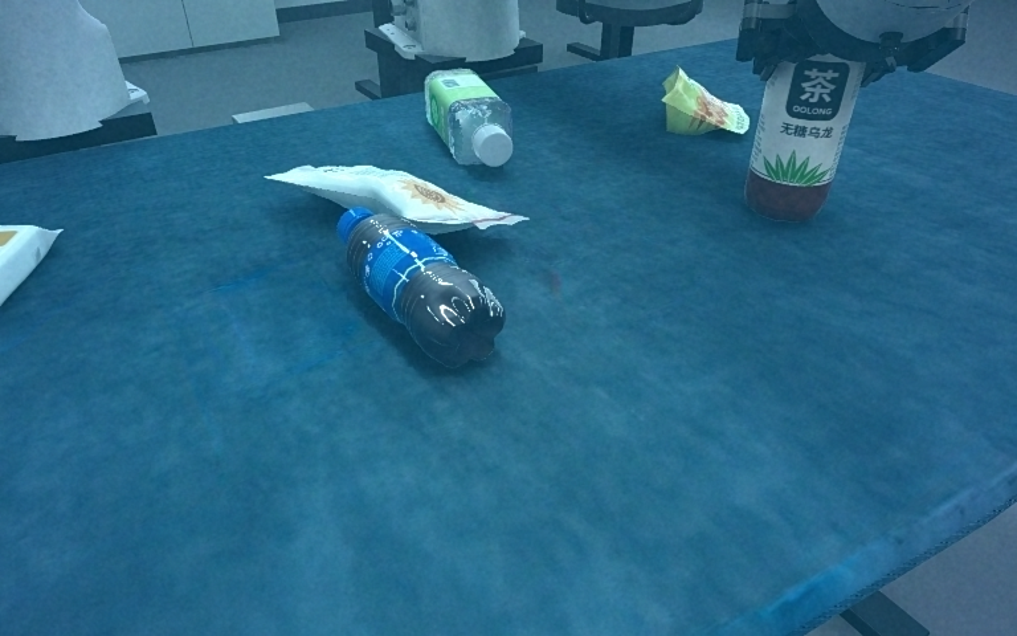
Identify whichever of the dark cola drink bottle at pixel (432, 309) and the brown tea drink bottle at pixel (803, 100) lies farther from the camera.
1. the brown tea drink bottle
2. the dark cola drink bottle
1
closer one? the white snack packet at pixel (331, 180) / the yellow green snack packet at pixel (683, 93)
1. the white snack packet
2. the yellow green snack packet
1
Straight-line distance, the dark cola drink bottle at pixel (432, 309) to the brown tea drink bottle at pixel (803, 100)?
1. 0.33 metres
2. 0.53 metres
1
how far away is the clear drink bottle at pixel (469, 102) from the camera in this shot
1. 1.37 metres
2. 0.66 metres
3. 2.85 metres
2
